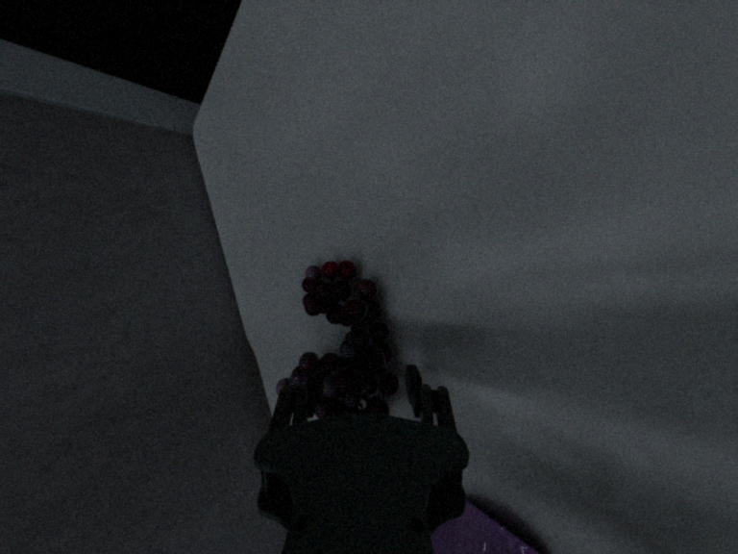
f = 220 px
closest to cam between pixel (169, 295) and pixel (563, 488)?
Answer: pixel (563, 488)
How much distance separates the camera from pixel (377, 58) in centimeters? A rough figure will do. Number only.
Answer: 15
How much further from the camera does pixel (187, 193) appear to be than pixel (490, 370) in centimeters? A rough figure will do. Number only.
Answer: 25
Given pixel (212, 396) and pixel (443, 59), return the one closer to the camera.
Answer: pixel (443, 59)
